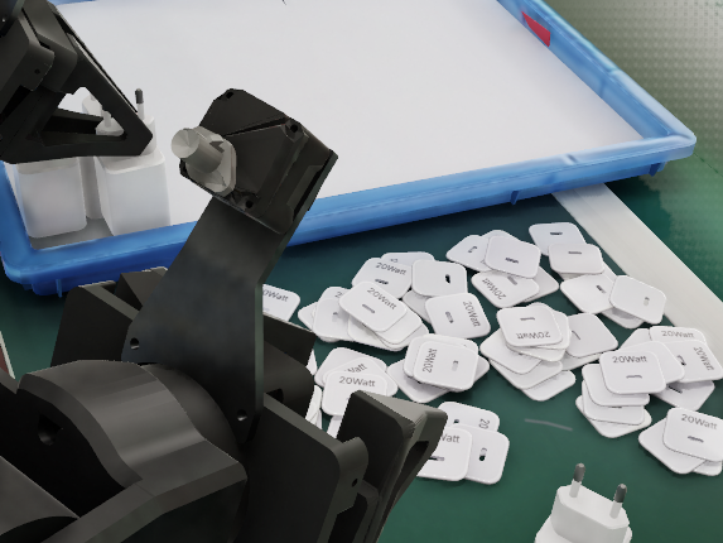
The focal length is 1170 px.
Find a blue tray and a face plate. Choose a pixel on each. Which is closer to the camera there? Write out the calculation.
Blue tray: pixel (631, 99), depth ≈ 79.4 cm
Face plate: pixel (430, 360), depth ≈ 60.3 cm
Depths: 60.3 < 79.4
Closer: face plate
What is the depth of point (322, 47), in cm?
84.9
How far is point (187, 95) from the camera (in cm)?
78.2
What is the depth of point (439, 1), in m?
0.921
